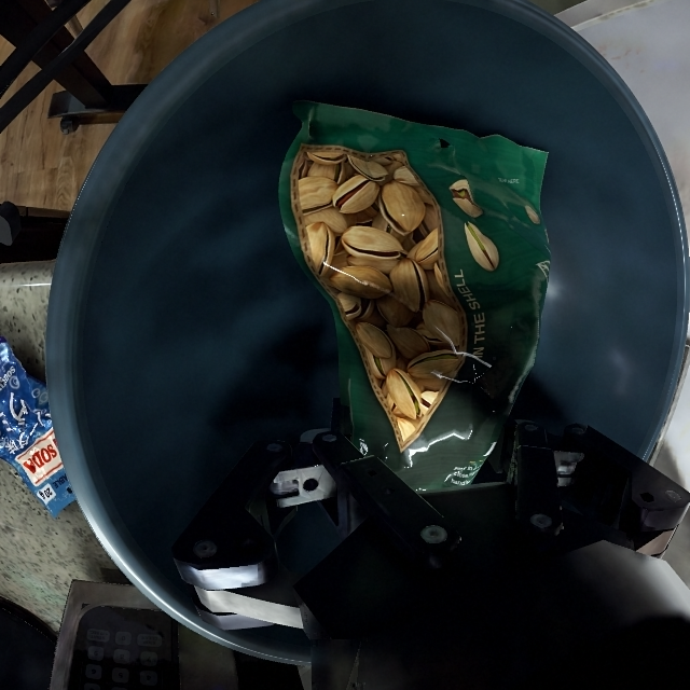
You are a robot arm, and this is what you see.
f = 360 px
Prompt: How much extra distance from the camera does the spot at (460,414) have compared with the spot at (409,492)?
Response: The spot at (460,414) is 4.8 centimetres farther back.

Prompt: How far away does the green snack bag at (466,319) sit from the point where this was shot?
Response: Close to 11.4 centimetres.

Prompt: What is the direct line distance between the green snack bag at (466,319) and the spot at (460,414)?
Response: Best guess: 3.8 centimetres.

